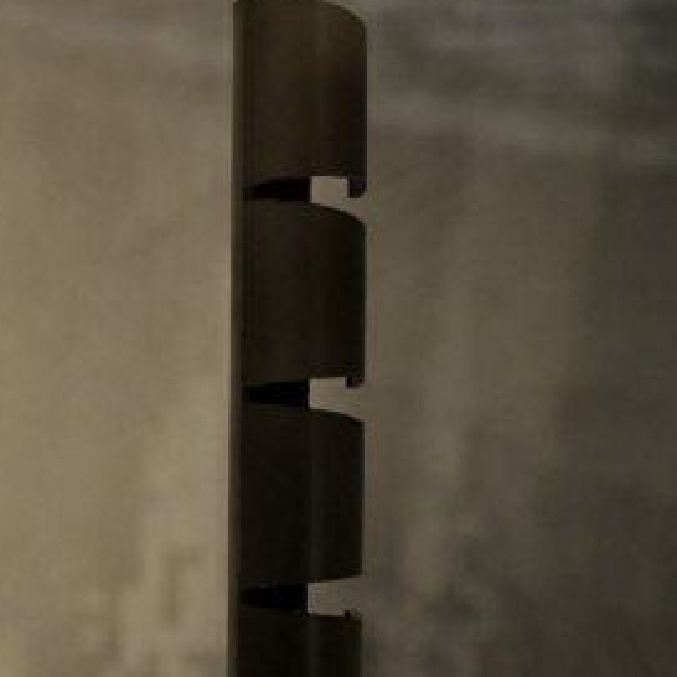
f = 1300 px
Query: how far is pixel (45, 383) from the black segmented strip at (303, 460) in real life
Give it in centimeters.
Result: 16.4 cm
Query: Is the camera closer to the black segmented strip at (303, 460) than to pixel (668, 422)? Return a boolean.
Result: true
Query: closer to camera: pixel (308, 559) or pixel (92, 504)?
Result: pixel (308, 559)
